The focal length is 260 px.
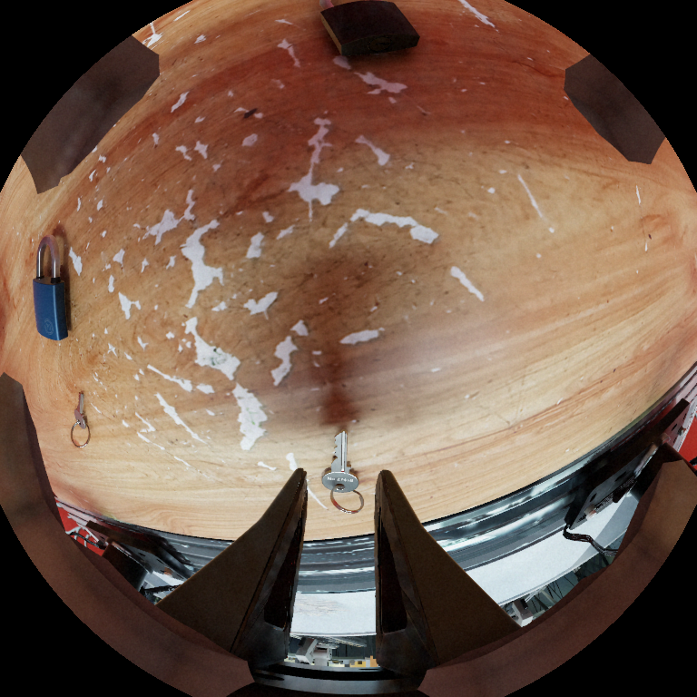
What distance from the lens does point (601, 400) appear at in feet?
0.374

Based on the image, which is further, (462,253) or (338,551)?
(338,551)

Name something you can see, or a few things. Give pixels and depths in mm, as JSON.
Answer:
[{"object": "blue padlock", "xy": [53, 306], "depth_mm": 79}, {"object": "black padlock", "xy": [350, 51], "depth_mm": 53}, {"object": "key", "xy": [349, 479], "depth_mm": 122}]

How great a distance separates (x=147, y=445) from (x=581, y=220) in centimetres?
27.1

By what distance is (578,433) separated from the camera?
0.123m

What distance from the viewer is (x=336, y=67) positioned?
0.199 ft

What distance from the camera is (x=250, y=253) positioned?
0.291ft

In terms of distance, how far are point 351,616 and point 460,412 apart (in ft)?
1.348

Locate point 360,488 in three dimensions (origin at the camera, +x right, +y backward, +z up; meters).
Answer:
(0.007, -0.131, -0.077)

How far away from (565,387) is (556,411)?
1.6 centimetres

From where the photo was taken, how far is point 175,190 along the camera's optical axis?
0.078 metres

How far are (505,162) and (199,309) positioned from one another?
5.51 inches

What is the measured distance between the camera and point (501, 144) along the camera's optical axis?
2.79 inches

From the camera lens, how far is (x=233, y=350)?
4.03 inches

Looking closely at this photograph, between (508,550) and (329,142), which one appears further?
(508,550)

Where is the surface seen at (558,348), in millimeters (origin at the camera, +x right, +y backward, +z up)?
(104, -101, 0)

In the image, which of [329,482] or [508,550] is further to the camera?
[508,550]

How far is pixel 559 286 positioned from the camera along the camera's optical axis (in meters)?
0.091
